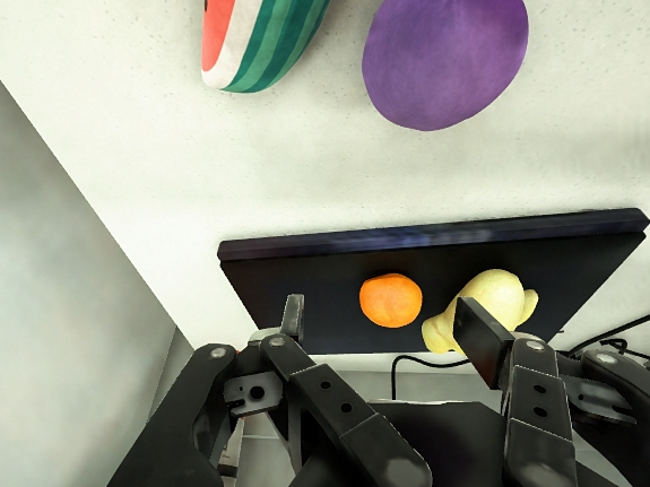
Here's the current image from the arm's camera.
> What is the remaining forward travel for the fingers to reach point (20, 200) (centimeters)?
13.9 centimeters more.
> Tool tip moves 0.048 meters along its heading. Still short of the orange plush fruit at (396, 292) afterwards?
Yep
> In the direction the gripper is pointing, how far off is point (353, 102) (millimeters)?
Approx. 72 millimeters.
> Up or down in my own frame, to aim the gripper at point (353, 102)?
In the tool frame, the vertical direction toward point (353, 102) is up.
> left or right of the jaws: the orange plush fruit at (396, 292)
From what I can see, right.
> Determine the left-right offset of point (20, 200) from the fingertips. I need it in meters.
Roughly 0.293 meters to the left.
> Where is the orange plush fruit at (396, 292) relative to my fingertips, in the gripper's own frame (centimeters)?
The gripper should go 3.9 centimeters to the right, 4.1 centimeters down and 10.7 centimeters forward.
